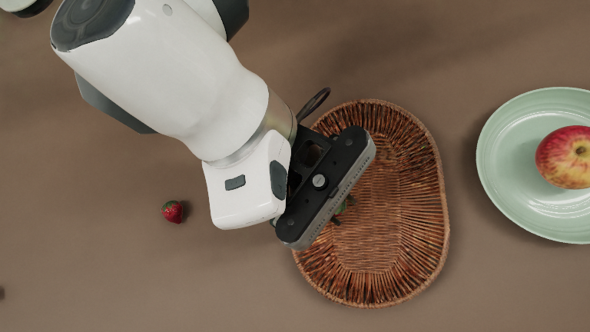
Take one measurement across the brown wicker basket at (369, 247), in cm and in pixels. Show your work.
True size ≈ 28.0 cm
Edges: (360, 308), (392, 103)
Apparent size = √((392 − 360)² + (308 − 103)²) = 207 px
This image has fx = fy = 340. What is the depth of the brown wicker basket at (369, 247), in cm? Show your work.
Depth = focal length × true size ÷ apparent size = 340 × 28.0 ÷ 207 = 46.0 cm
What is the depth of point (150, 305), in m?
0.523
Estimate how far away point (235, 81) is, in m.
0.249
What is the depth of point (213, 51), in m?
0.231
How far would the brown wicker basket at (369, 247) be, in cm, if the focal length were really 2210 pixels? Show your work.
Depth = focal length × true size ÷ apparent size = 2210 × 28.0 ÷ 207 = 298.9 cm
